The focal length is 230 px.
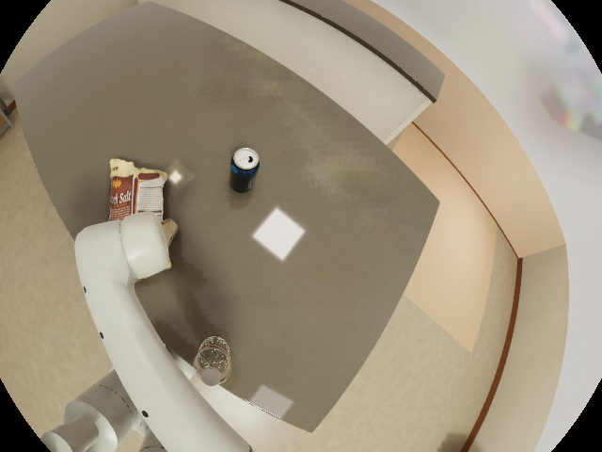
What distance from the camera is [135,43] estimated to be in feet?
2.007

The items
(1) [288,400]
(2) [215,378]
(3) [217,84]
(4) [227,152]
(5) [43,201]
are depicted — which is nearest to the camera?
(2) [215,378]

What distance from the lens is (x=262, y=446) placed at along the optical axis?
99.0 centimetres

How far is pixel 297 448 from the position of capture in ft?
3.418

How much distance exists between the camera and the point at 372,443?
117.7 centimetres

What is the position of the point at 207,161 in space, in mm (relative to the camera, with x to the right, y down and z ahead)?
(-251, -173, 572)

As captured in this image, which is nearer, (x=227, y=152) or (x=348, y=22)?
(x=227, y=152)

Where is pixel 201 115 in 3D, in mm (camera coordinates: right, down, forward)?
(-302, -336, 608)

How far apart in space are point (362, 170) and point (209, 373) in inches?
27.34

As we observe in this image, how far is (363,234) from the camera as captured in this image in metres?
0.658

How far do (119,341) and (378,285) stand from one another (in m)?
0.616

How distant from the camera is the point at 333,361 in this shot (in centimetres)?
52.0

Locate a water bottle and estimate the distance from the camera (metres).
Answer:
(213, 351), 0.314 metres

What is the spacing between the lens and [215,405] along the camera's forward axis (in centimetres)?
101.5

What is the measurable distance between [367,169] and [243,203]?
42.9 cm

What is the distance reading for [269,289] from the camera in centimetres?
52.9

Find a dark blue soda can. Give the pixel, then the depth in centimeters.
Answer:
(245,180), 50.4 centimeters

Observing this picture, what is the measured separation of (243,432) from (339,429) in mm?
659

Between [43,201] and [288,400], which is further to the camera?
[43,201]
